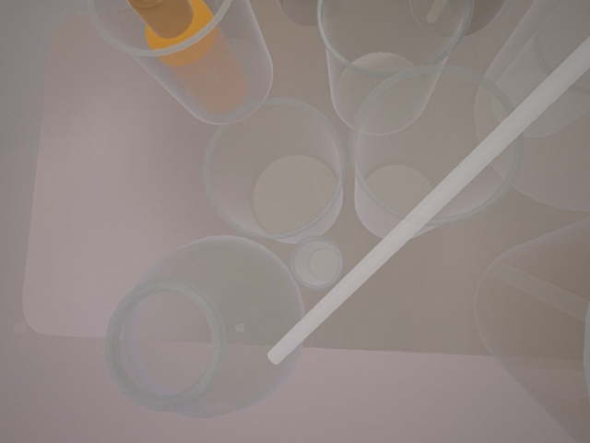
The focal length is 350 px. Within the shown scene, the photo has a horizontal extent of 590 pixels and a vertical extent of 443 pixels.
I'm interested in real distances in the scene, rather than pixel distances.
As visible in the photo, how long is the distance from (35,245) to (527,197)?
24.8 centimetres

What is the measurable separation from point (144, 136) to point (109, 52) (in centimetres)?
5.7

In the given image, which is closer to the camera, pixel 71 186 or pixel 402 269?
pixel 402 269

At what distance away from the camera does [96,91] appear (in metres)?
0.198

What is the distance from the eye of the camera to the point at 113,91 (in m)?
0.196

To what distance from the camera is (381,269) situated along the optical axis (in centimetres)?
16.1

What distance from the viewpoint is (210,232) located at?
17.6cm

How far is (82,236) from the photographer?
0.614ft

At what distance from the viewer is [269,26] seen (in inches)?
7.32

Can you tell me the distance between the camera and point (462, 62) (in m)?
0.167

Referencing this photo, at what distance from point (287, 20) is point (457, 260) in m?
0.148

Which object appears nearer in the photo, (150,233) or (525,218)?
(525,218)

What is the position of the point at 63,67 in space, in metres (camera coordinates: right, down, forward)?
(-0.134, -0.089, 0.204)

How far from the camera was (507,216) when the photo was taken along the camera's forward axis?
6.11 inches

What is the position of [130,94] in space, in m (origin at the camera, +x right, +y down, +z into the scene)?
(-0.091, -0.070, 0.194)

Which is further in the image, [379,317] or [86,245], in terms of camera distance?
[86,245]

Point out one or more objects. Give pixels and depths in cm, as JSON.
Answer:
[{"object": "small clear vial", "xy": [325, 268], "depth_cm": 16.4}, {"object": "round glass flask", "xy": [169, 344], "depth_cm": 14.5}, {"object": "clear beaker", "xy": [290, 168], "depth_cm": 17.3}, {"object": "white stirring rod", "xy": [445, 190], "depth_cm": 8.0}]

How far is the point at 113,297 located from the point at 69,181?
70 millimetres
